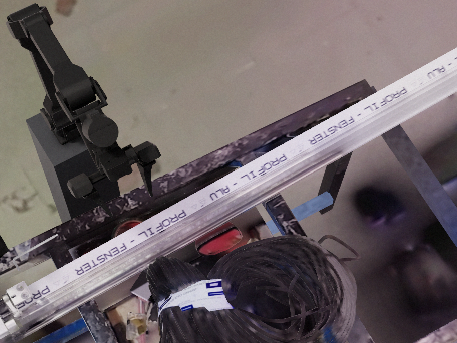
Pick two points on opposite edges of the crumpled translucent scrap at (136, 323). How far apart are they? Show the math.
True span ~ 5.5 cm
Edges: (136, 337), (137, 313)
Apparent span = sqrt((137 - 136)**2 + (337 - 313)**2) = 24 px
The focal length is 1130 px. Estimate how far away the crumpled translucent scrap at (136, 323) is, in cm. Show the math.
Depth = focal length * true span / apparent span = 1130 * 5.5 / 24 = 259.0 cm
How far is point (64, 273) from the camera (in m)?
2.396
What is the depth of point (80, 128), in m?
2.166
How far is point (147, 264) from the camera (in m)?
2.490
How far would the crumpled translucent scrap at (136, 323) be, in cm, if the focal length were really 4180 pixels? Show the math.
Depth = focal length * true span / apparent span = 4180 * 5.5 / 24 = 957.9 cm
